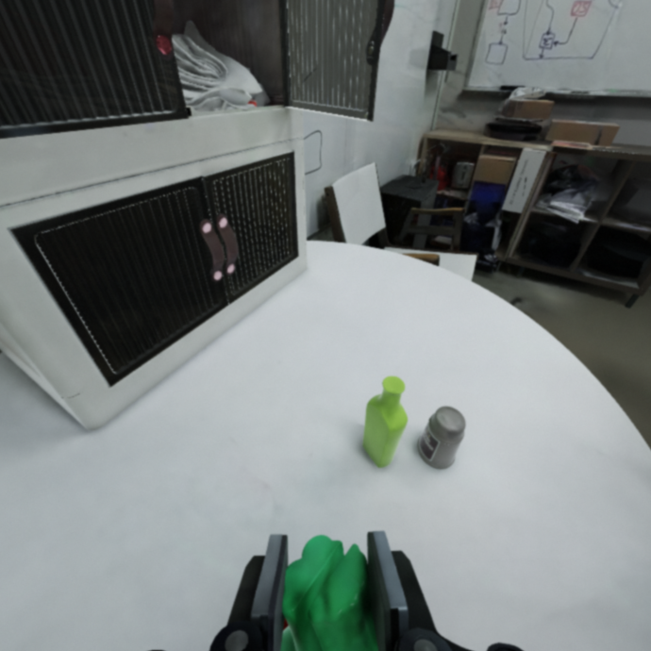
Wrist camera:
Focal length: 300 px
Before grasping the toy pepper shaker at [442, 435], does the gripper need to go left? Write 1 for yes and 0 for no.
0
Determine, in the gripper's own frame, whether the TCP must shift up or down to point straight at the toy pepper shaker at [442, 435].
down
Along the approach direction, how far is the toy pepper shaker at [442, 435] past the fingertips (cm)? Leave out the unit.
20.8
